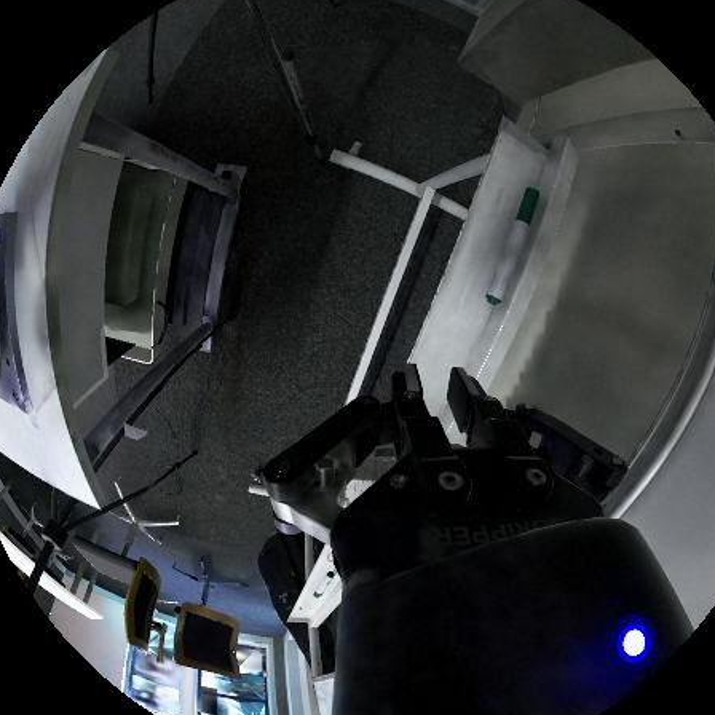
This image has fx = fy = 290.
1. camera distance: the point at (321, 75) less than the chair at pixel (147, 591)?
Yes
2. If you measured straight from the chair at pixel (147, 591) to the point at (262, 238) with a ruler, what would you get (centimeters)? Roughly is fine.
That's roughly 174 centimeters.
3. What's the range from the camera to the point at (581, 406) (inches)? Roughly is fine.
Approximately 16 inches.
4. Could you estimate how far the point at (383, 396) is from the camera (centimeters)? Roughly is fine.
The point at (383, 396) sits about 110 centimeters away.
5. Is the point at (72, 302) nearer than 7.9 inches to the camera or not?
No
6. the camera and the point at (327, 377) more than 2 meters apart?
No
